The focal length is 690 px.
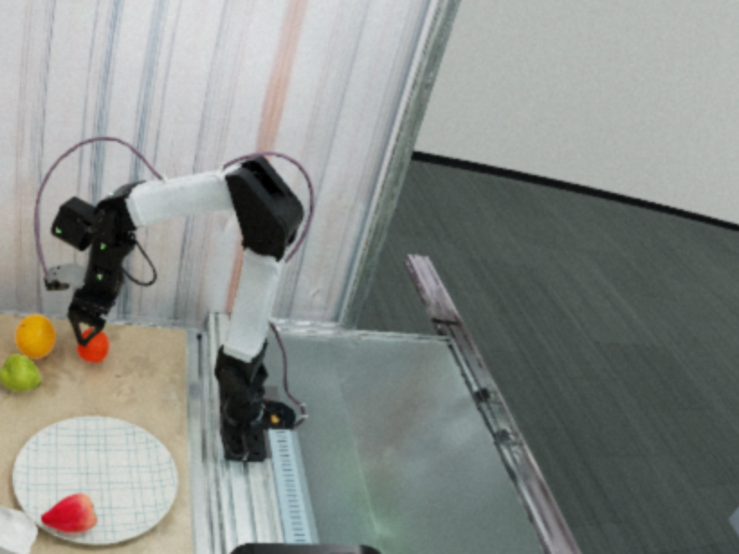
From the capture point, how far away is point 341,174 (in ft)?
4.260

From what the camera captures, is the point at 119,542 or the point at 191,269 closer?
the point at 119,542

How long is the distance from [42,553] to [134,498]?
0.543 ft

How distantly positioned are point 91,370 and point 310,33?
0.702m

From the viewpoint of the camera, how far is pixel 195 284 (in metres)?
1.356

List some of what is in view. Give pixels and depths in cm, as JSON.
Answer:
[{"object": "red strawberry", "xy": [71, 511], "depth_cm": 82.3}]

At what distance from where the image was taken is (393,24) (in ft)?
3.813

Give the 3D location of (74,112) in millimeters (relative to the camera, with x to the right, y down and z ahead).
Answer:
(-516, -293, 1119)

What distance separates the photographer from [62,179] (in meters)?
1.177

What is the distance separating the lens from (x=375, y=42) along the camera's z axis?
1.174 meters

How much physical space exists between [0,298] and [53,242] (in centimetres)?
17.9

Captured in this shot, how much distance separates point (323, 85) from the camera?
119.8cm

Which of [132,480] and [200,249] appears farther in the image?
[200,249]

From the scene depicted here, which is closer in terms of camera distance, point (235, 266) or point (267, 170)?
point (267, 170)

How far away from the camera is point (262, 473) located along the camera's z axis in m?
1.055

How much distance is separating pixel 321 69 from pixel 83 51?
416 millimetres

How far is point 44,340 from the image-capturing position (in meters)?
1.104

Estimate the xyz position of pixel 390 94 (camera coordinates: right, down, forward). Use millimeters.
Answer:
(37, -333, 1233)
